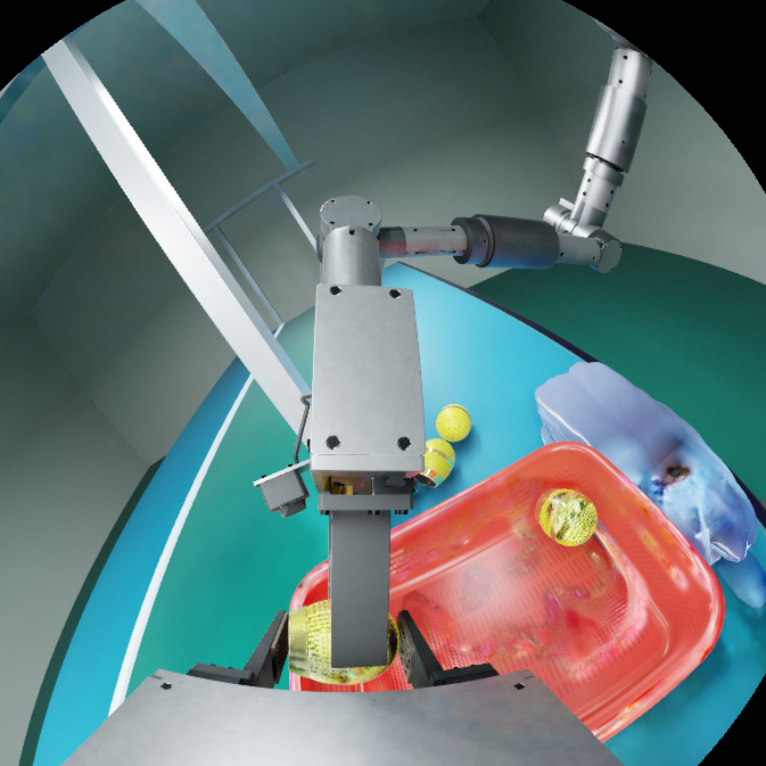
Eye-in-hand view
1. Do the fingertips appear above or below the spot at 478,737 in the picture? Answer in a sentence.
The fingertips appear above the spot at 478,737 in the picture.
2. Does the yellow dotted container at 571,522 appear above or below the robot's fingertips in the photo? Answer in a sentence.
The yellow dotted container at 571,522 appears above the robot's fingertips in the photo.
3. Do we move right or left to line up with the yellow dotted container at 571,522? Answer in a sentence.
To line up with the yellow dotted container at 571,522, the gripper must shift right.
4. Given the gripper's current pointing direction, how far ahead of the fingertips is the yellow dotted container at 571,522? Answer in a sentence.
Depth-wise, along the approach, the yellow dotted container at 571,522 lies in front of the fingers by 0.063 m.
